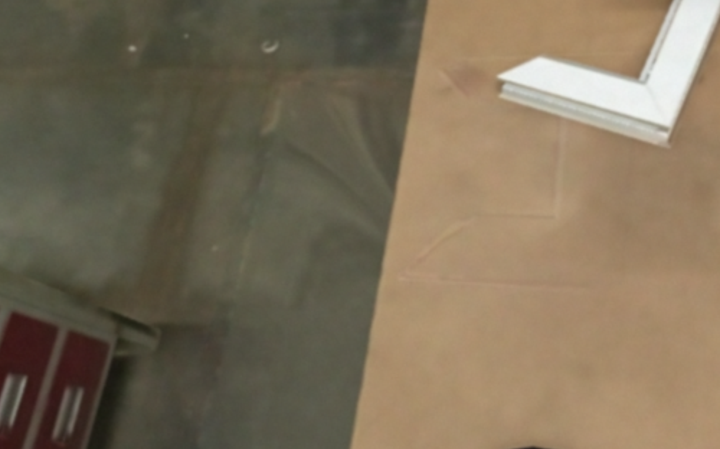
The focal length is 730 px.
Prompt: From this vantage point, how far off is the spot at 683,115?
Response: 74.7 cm

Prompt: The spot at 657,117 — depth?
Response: 71.7 cm

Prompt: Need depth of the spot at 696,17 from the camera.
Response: 74.3 cm

